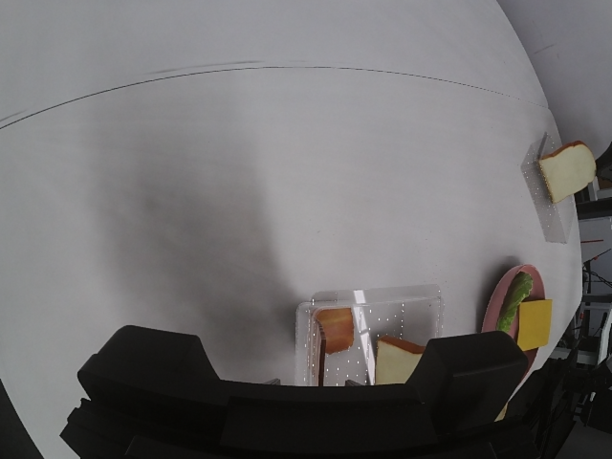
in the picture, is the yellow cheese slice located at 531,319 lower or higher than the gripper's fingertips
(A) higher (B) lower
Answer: (A)
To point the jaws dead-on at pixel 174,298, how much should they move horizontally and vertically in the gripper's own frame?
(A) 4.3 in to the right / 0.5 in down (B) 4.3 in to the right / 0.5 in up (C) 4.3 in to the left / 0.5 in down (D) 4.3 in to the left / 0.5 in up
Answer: (D)
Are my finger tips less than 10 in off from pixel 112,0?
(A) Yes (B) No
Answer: (B)
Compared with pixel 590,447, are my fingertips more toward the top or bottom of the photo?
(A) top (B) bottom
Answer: (A)
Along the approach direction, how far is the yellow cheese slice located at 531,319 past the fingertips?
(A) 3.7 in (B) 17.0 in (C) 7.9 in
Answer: (C)
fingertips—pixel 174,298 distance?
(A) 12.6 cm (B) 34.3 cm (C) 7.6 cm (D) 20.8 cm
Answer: (A)
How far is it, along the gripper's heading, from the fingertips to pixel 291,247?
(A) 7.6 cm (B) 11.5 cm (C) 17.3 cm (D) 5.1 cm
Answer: (B)
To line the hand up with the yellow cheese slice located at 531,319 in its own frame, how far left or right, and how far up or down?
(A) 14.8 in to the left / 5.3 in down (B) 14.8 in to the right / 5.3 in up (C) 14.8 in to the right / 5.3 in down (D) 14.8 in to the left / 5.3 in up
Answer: (C)
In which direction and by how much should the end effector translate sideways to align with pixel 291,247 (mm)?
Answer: 20 mm to the left
